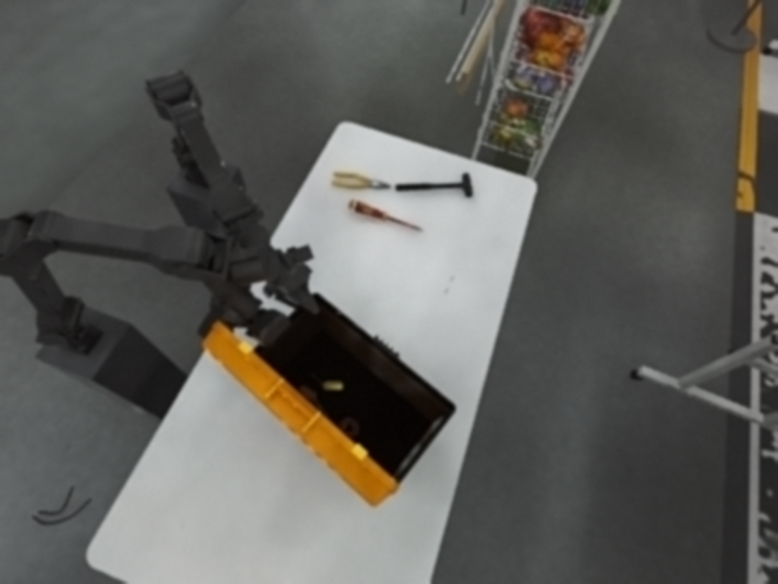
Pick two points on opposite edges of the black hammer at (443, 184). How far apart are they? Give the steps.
True size: about 20.5 cm
Opposite edges: (395, 184), (470, 184)
Apparent size = 470 - 395 = 75 px
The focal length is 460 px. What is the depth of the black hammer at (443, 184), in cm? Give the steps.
Distance = focal length * true size / apparent size = 460 * 20.5 / 75 = 125.7 cm
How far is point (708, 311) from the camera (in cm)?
198.7
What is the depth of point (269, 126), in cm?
235.4
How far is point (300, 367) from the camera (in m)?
0.997
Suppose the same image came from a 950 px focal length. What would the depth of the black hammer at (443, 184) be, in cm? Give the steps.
Distance = focal length * true size / apparent size = 950 * 20.5 / 75 = 259.7 cm
